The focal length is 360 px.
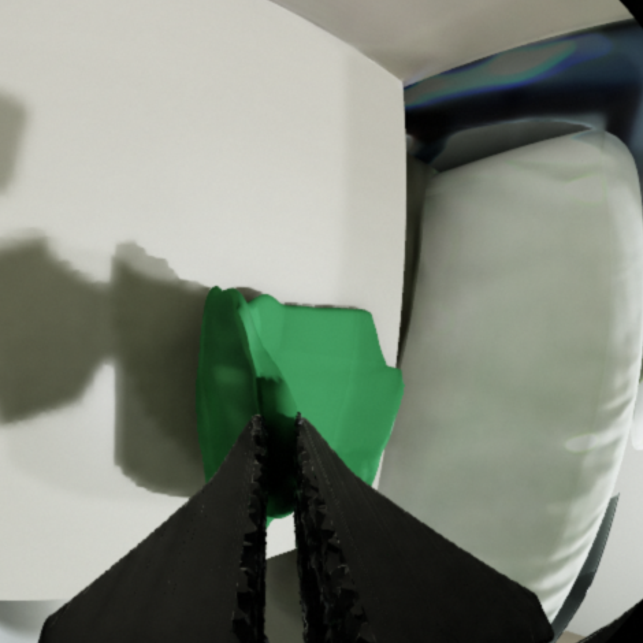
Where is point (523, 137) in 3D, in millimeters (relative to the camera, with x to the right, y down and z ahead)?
(194, -164, 274)

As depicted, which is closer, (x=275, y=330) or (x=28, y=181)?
(x=28, y=181)

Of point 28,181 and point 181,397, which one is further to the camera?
point 181,397

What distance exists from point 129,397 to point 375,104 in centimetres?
26.3

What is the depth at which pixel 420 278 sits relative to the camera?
14.42 inches

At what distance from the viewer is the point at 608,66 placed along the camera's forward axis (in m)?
0.154

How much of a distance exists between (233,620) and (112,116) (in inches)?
7.24

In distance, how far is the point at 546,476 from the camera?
234 millimetres

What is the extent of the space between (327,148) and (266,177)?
0.055 m

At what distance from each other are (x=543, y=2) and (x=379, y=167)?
179mm

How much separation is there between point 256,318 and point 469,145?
28.5 cm

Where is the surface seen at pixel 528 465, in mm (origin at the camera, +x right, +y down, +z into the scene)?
(168, 117, 247)

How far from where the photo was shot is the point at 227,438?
0.375 feet

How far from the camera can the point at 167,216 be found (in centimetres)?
15.6

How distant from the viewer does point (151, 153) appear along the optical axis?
14.6cm

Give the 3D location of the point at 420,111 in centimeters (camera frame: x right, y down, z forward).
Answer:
(9.4, -18.5, 28.2)

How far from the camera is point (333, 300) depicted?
9.09 inches

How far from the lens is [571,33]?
0.520 ft

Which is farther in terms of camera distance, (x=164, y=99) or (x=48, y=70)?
(x=164, y=99)

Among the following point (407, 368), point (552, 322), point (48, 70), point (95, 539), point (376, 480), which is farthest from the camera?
point (407, 368)

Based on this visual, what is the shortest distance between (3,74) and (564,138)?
38.2cm

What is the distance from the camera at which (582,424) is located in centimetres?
22.1

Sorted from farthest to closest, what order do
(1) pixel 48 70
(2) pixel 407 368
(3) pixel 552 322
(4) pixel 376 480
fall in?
(2) pixel 407 368 > (4) pixel 376 480 > (3) pixel 552 322 > (1) pixel 48 70
